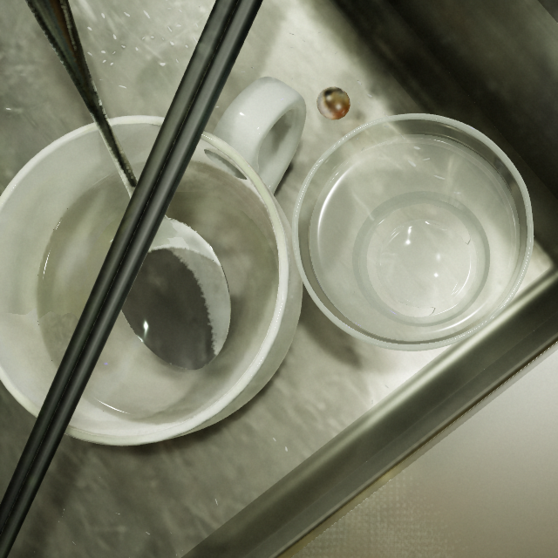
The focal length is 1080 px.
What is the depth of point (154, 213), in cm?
34.4
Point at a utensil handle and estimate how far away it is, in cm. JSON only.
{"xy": [45, 12], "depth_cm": 33.2}
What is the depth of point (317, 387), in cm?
41.3
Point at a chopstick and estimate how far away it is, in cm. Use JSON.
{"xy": [200, 119], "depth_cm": 34.5}
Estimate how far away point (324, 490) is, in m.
0.399
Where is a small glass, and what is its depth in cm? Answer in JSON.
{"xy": [429, 196], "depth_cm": 35.3}
